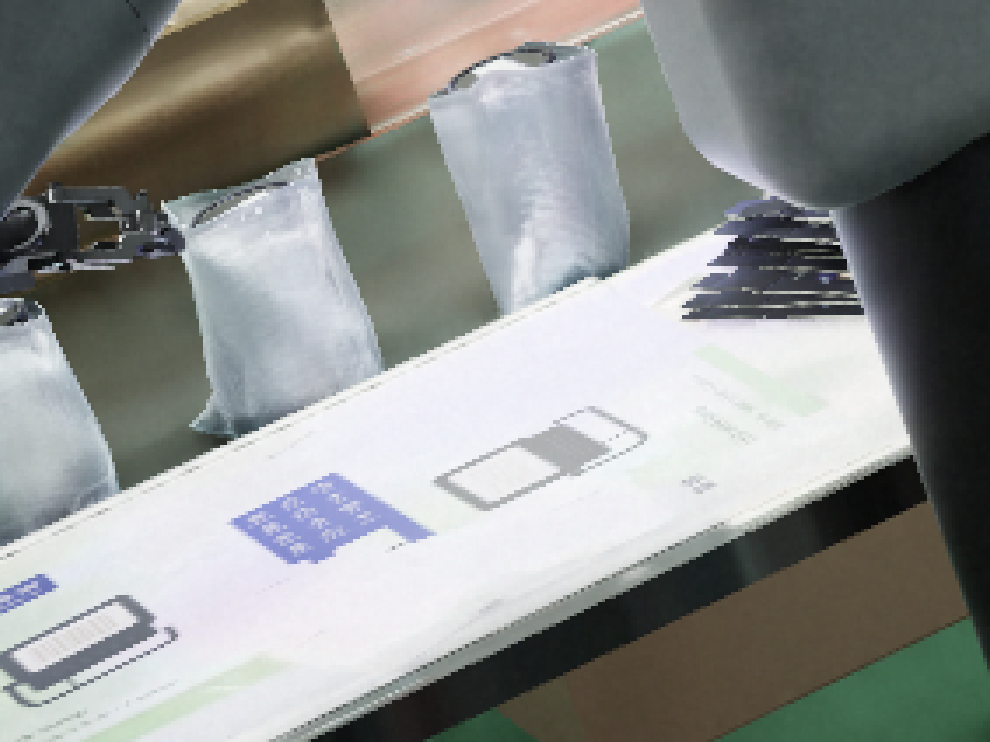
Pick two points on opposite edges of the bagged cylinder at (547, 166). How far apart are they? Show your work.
Real size ≈ 8.6 cm
Edge pixels: (462, 197), (612, 144)
Apparent size = √((612 - 462)² + (197 - 144)²) = 159 px
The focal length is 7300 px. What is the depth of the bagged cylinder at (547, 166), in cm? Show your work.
Distance = focal length · real size / apparent size = 7300 · 8.6 / 159 = 394.8 cm
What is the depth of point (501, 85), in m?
3.905
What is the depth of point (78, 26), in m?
3.081
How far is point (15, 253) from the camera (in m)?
3.489
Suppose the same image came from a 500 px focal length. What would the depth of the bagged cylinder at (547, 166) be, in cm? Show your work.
Distance = focal length · real size / apparent size = 500 · 8.6 / 159 = 27.0 cm
